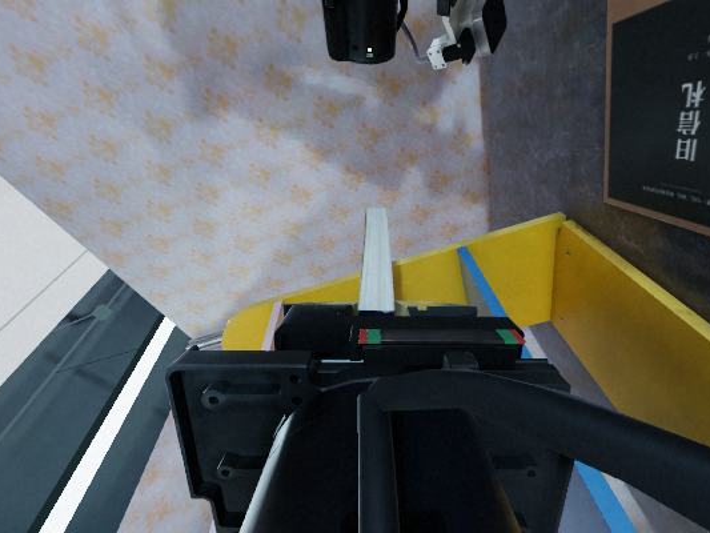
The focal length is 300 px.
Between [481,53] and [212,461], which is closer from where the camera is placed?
[212,461]

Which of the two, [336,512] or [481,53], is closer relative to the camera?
[336,512]

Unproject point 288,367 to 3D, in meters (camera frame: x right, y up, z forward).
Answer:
(-0.015, -0.023, 0.071)

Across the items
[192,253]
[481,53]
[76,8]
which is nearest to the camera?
[481,53]

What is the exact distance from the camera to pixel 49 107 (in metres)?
0.57

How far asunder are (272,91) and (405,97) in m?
0.25

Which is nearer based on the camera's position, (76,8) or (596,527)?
(596,527)

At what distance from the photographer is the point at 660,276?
245mm

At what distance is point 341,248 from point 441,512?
74.0 centimetres

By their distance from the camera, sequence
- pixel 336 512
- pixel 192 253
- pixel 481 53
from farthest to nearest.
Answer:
pixel 192 253 > pixel 481 53 > pixel 336 512

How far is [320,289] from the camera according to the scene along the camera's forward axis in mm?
425

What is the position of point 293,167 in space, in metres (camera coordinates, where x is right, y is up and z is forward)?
(-0.125, 0.211, 0.644)

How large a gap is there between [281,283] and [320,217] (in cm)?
23.6

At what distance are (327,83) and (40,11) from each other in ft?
1.41

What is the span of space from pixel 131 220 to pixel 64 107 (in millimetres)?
229

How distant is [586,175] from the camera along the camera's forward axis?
0.30 metres

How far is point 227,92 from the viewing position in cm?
55.8

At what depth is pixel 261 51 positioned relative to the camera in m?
0.52

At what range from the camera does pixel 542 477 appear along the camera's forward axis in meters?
0.08

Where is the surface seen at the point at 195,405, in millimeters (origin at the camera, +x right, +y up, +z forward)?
(-41, -36, 81)

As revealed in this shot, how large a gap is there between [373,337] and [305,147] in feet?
2.00

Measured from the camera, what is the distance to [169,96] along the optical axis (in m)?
0.56

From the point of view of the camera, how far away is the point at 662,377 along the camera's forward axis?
0.26 meters
